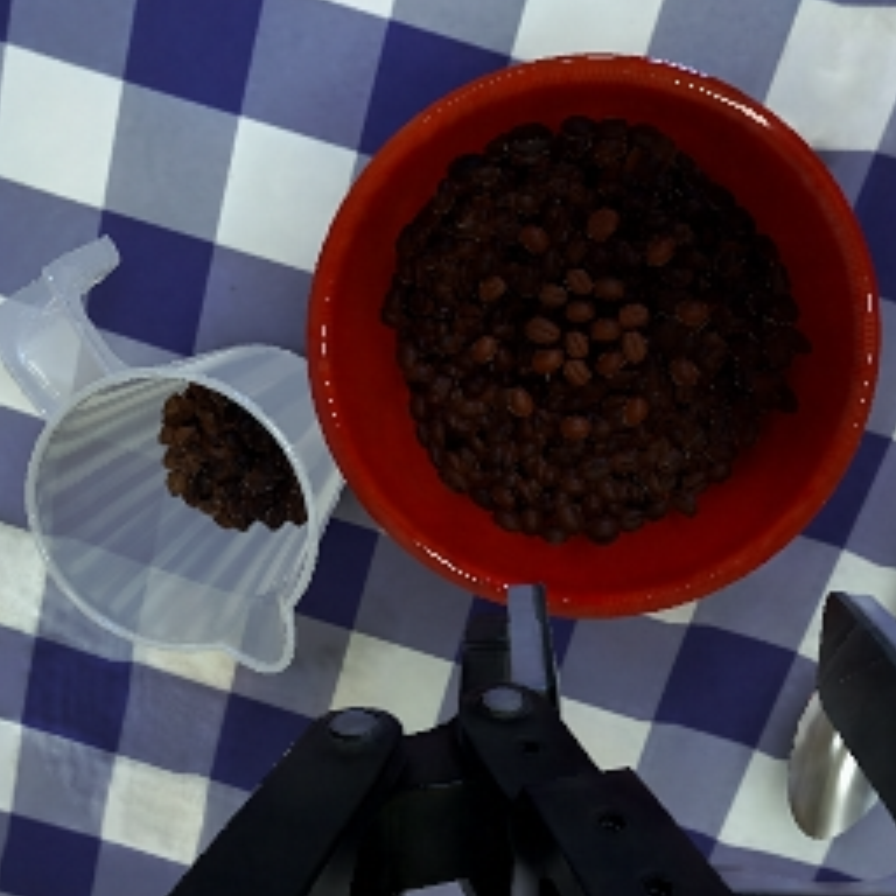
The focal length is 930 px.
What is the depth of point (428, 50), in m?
0.300
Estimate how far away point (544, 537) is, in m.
0.311
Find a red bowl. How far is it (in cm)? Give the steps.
Location: (743, 540)
Edges: (392, 539), (797, 133)
Size in pixels = √((797 − 392)² + (539 − 133)²) = 573 px
Actual size ≈ 16.2 cm
Distance = focal length × actual size / size in pixels = 930 × 16.2 / 573 = 26.3 cm
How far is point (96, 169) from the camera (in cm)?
32.0
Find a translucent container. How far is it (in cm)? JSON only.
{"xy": [110, 519], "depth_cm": 29.4}
